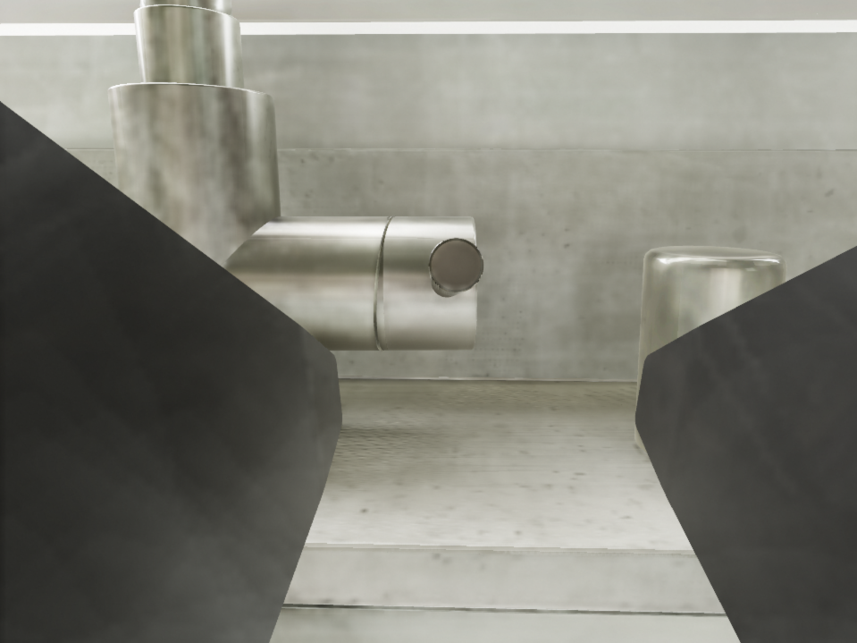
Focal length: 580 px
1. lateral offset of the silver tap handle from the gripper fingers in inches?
0.6 inches left
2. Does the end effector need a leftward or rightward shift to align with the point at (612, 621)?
Right
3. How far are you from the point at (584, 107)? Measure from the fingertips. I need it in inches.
7.7 inches
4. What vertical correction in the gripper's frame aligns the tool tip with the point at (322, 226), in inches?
0.5 inches down
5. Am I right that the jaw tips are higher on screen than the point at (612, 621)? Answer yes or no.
Yes
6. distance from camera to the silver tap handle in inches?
6.8 inches
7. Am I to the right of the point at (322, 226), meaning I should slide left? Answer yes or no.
Yes
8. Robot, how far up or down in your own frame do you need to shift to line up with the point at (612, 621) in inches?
3.6 inches down
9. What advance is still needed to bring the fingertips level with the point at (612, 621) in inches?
1.1 inches
